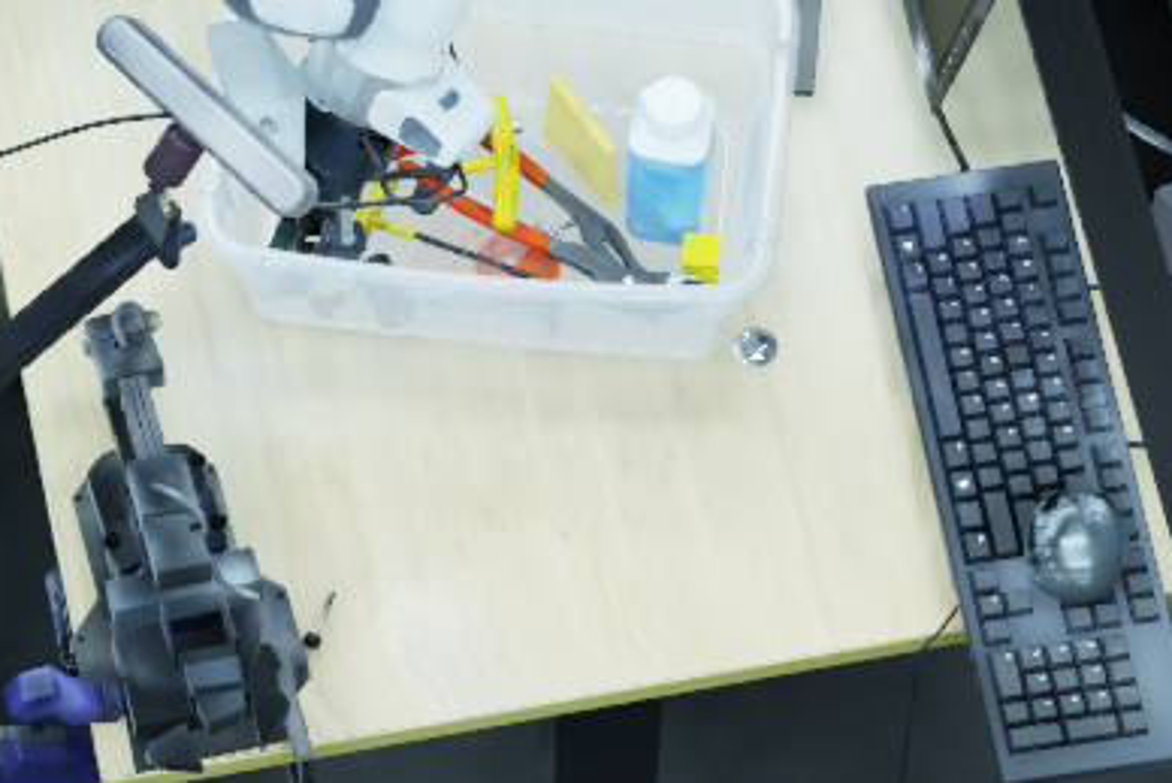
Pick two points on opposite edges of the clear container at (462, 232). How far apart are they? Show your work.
Actual size ≈ 7.2 cm
Edge pixels: (432, 217), (519, 262)
Apparent size = √((519 − 432)² + (262 − 217)²) = 98 px
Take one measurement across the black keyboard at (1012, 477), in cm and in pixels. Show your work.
Actual size ≈ 13.9 cm
Edge pixels: (933, 496), (1129, 451)
Apparent size = √((1129 − 933)² + (496 − 451)²) = 201 px
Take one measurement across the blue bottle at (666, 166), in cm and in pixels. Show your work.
Actual size ≈ 5.9 cm
Edge pixels: (628, 163), (712, 170)
Apparent size = √((712 − 628)² + (170 − 163)²) = 84 px
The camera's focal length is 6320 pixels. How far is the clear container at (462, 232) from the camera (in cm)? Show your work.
Distance from the camera = focal length × actual size ÷ apparent size = 6320 × 7.2 ÷ 98 = 464.3 cm
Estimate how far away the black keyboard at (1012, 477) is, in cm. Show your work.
Distance from the camera = focal length × actual size ÷ apparent size = 6320 × 13.9 ÷ 201 = 437.1 cm
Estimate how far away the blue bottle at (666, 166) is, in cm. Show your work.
Distance from the camera = focal length × actual size ÷ apparent size = 6320 × 5.9 ÷ 84 = 443.9 cm
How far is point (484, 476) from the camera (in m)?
4.394
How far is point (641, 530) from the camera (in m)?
4.373
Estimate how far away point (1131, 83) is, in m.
5.413
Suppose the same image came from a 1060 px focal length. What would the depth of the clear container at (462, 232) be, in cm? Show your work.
Distance from the camera = focal length × actual size ÷ apparent size = 1060 × 7.2 ÷ 98 = 77.9 cm
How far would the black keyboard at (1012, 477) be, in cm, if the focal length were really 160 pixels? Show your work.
Distance from the camera = focal length × actual size ÷ apparent size = 160 × 13.9 ÷ 201 = 11.1 cm
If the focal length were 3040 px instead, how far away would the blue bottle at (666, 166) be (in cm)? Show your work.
Distance from the camera = focal length × actual size ÷ apparent size = 3040 × 5.9 ÷ 84 = 213.5 cm
